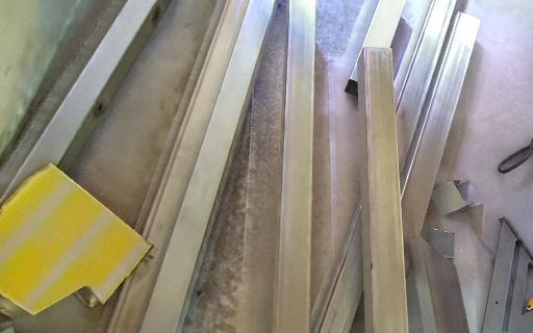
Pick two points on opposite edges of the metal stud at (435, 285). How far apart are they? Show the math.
Physical size ≈ 5.9 cm
Opposite edges: (417, 289), (458, 282)
Size in pixels = √((458 - 417)² + (289 - 282)²) = 42 px
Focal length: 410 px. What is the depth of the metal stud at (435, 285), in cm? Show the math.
Depth = focal length × physical size / size in pixels = 410 × 5.9 / 42 = 57.6 cm
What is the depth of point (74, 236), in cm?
63.4
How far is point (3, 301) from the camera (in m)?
0.640
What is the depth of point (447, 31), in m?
0.810
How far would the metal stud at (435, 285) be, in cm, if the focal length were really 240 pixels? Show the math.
Depth = focal length × physical size / size in pixels = 240 × 5.9 / 42 = 33.7 cm
